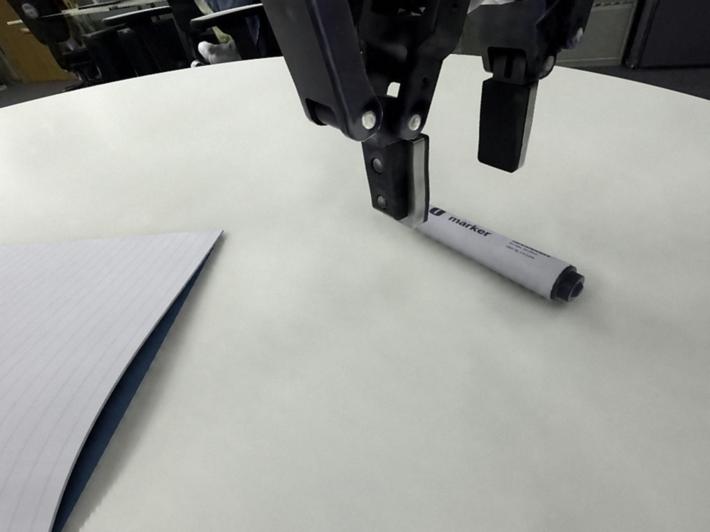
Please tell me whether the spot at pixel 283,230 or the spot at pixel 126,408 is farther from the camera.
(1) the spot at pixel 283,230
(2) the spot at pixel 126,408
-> (1)
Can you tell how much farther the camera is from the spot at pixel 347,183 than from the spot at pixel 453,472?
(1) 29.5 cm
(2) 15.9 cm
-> (2)
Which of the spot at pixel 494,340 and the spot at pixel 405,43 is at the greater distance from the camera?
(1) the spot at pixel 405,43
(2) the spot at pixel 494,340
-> (2)
